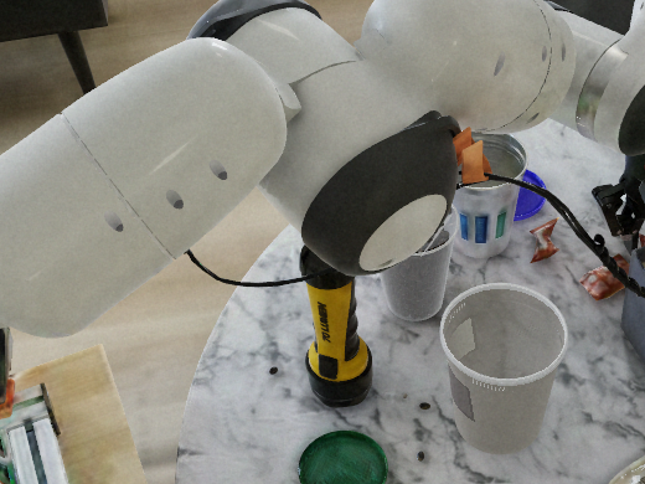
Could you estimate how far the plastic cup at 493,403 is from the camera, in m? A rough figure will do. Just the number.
1.1
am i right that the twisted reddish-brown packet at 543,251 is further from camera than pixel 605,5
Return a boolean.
false
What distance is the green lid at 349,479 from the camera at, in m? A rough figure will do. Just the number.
1.1
